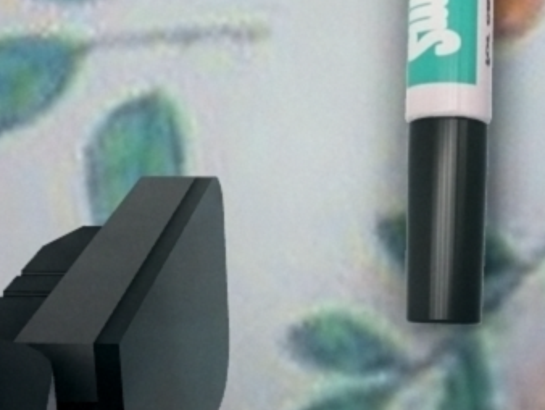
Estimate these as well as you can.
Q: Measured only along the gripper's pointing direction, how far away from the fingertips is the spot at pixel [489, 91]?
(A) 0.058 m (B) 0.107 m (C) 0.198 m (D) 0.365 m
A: (B)
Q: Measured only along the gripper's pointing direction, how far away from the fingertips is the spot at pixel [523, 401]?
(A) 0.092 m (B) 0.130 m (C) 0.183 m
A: (A)
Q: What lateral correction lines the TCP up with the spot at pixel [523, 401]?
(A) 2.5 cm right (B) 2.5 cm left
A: (A)
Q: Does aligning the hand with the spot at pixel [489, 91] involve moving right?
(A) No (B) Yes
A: (B)
